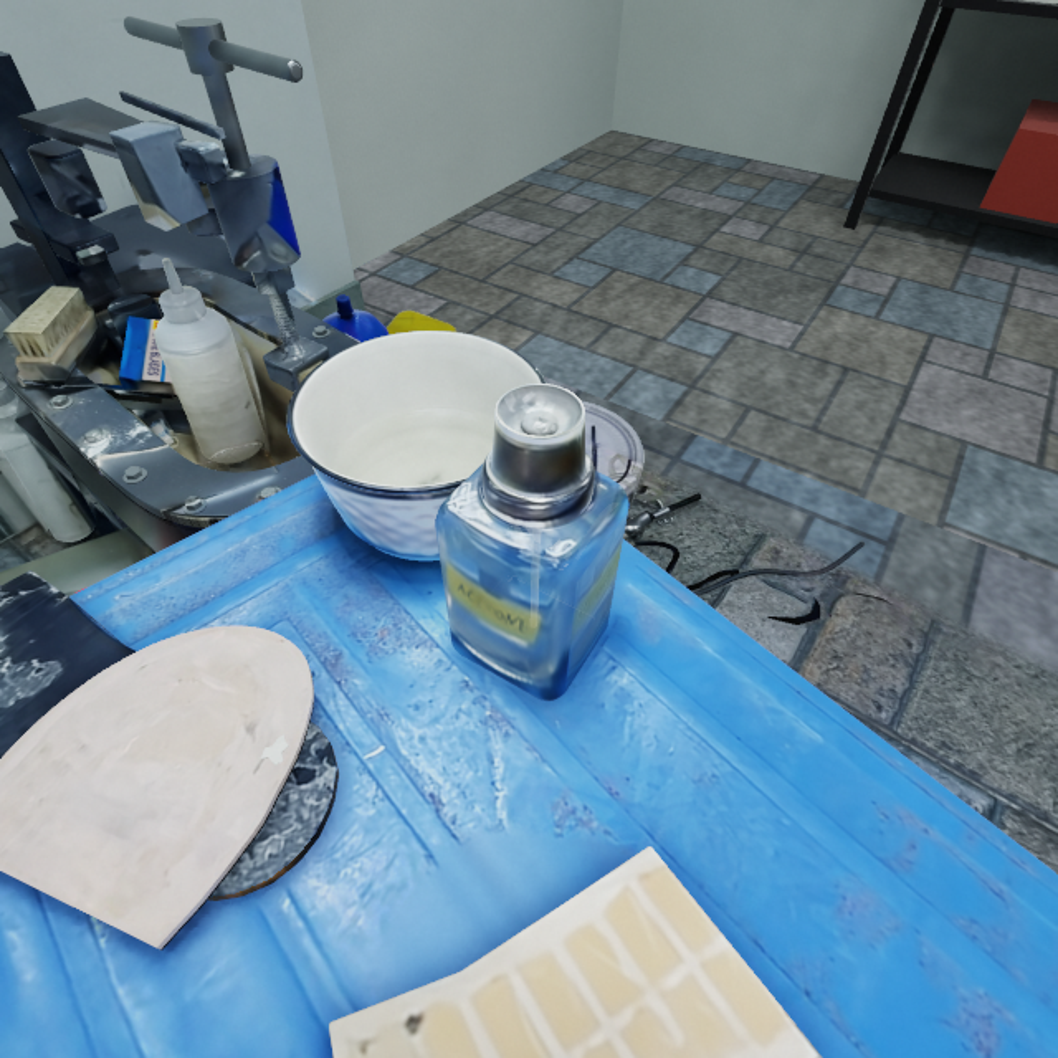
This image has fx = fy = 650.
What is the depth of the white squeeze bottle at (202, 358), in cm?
55.3
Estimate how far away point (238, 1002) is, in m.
0.197
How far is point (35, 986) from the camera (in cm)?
19.9
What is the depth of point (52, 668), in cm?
26.5
